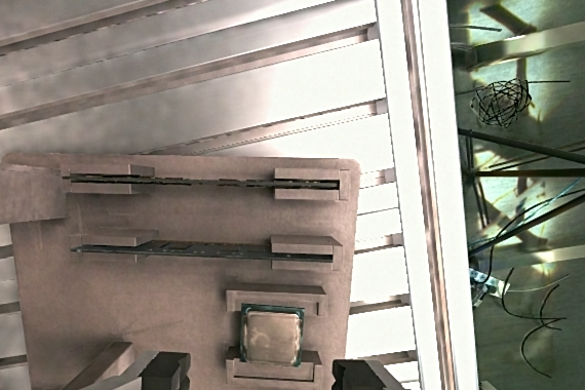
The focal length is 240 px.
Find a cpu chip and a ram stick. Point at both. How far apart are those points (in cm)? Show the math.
Cpu chip: at (258, 342), depth ≈ 13.8 cm
Ram stick: at (203, 252), depth ≈ 12.0 cm
Offset in the image plane ≈ 6.1 cm
Depth offset = 13.8 - 12.0 = 1.8 cm
Straight-line distance = √(offset in the image plane² + depth offset²) = √(6.1² + 1.8²) = 6.4 cm
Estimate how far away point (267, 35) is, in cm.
13.3
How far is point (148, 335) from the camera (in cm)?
15.8
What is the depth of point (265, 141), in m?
0.142
